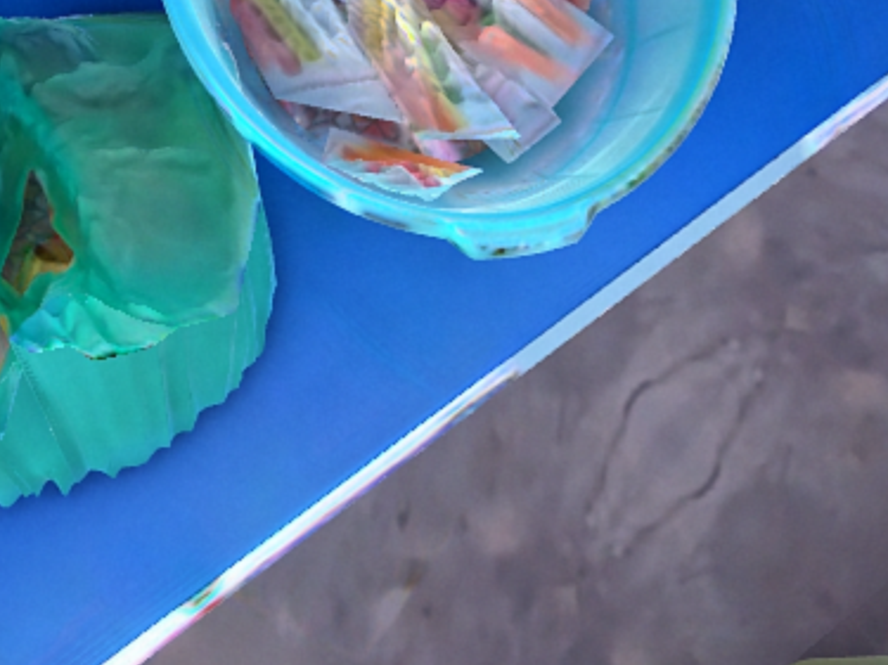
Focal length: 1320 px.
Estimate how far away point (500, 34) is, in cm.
72.6
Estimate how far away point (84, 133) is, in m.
0.66
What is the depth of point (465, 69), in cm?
71.3
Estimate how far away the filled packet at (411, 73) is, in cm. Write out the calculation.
Real span ~ 4.3 cm
Endpoints: (388, 90), (450, 47)
Apparent span = sqrt((450 - 388)**2 + (90 - 47)**2) = 75 px
Distance from the camera = focal length * real span / apparent span = 1320 * 4.3 / 75 = 75.7 cm
